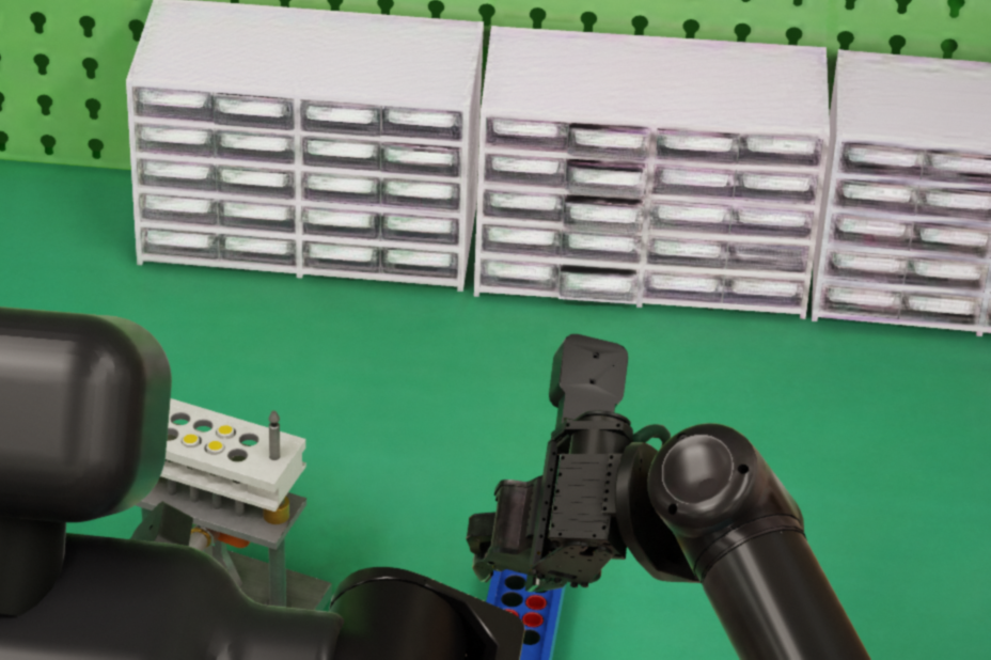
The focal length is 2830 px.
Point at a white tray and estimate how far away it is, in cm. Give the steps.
Position in the image: (255, 486)
Edges: (220, 494), (242, 419)
Size in pixels = √((242 − 220)² + (494 − 419)²) = 78 px
Real size ≈ 6.7 cm
Distance = focal length × real size / size in pixels = 2830 × 6.7 / 78 = 243.1 cm
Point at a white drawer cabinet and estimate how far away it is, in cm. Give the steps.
Position in the image: (389, 167)
Edges: (291, 273), (311, 9)
Size in pixels = √((311 − 291)² + (273 − 9)²) = 265 px
Real size ≈ 26.0 cm
Distance = focal length × real size / size in pixels = 2830 × 26.0 / 265 = 277.7 cm
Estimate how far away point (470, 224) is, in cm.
282.9
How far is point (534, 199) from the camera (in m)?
2.708
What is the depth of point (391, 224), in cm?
274.6
